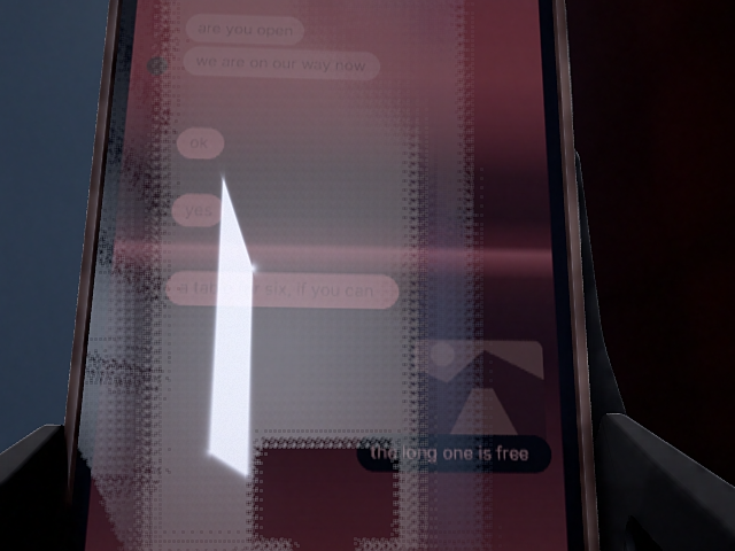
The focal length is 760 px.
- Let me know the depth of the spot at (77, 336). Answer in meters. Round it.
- 0.11 meters
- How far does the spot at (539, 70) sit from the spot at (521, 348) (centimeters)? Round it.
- 5 centimeters
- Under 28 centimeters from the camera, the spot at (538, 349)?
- yep
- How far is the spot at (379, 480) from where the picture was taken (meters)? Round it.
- 0.11 meters
